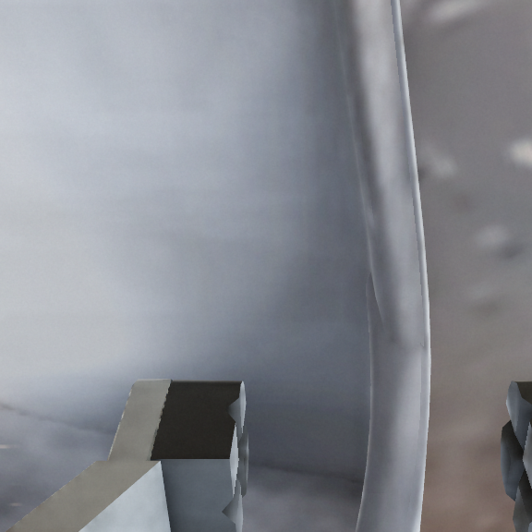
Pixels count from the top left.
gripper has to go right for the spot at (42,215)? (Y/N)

N

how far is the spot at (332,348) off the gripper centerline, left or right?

0.6 centimetres left

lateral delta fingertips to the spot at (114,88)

3.3 centimetres left

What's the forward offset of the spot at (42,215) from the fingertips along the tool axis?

about 0.7 centimetres

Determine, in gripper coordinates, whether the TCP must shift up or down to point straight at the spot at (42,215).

up

